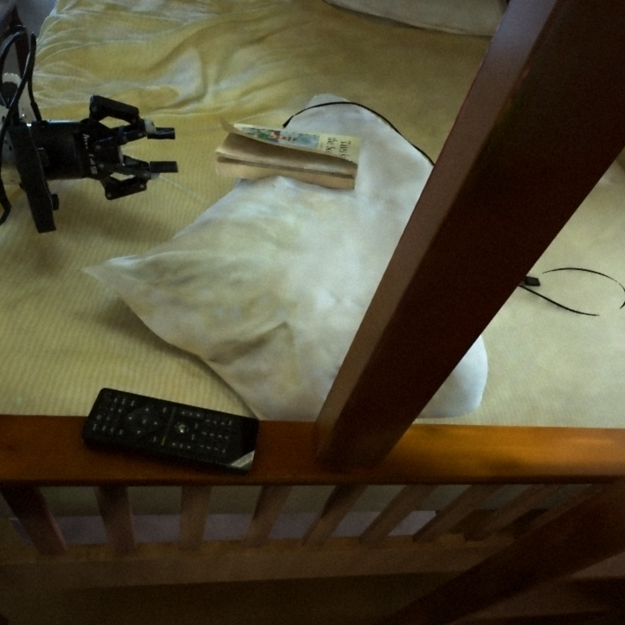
Of the book at column 339, row 160 and the spot at pixel column 433, row 91, the camera is closer to the book at column 339, row 160.
Between the black remote at column 222, row 440 and the spot at pixel column 233, row 605, the object deeper in the scene is the spot at pixel column 233, row 605.
Relative to the camera, the spot at pixel column 241, row 26 sits at a depth of 134.0 centimeters.
From the lens, the spot at pixel column 500, row 269 is about 30.6 centimeters away.
In camera coordinates, the spot at pixel column 389, row 21 has a depth of 177.2 centimeters.
Looking through the camera, the spot at pixel column 163, row 267 is about 59.7 centimeters away.
The black remote at column 222, row 440 and the book at column 339, row 160 sit about 43.7 centimeters from each other.
